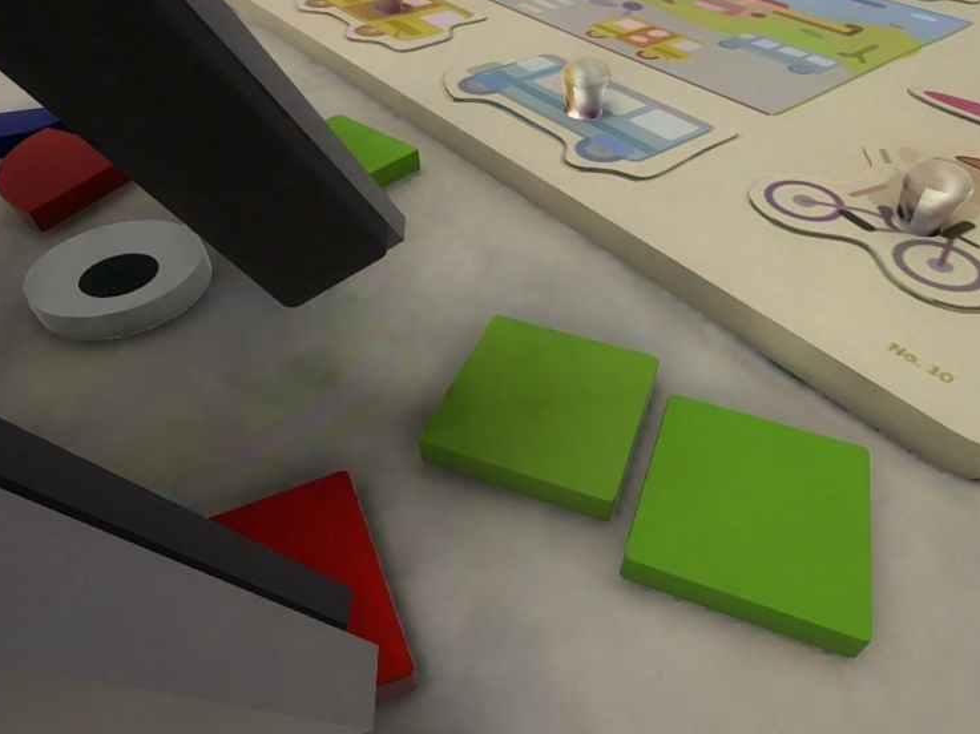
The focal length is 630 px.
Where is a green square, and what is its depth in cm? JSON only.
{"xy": [794, 536], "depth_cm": 6.9}
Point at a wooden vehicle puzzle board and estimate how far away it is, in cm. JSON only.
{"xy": [857, 49], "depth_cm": 17.3}
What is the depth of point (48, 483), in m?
0.023
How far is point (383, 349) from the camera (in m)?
0.095
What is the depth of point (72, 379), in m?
0.089
